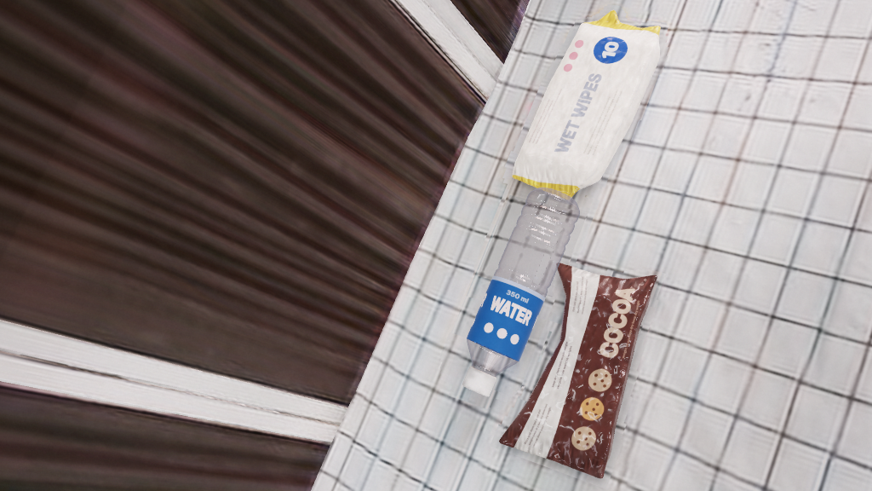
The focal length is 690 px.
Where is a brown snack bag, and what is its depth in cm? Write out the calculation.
Location: (583, 428)
Endpoints: (550, 460), (612, 277)
Apparent size = √((612 - 550)² + (460 - 277)²) = 193 px
Actual size ≈ 19.2 cm
Depth = focal length × actual size / apparent size = 690 × 19.2 / 193 = 68.6 cm
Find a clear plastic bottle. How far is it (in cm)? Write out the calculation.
Location: (503, 297)
Endpoints: (483, 371), (560, 191)
Apparent size = √((560 - 483)² + (371 - 191)²) = 196 px
Actual size ≈ 20.2 cm
Depth = focal length × actual size / apparent size = 690 × 20.2 / 196 = 71.1 cm
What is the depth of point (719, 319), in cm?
63.7
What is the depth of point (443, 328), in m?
0.802
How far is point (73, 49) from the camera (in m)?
0.554
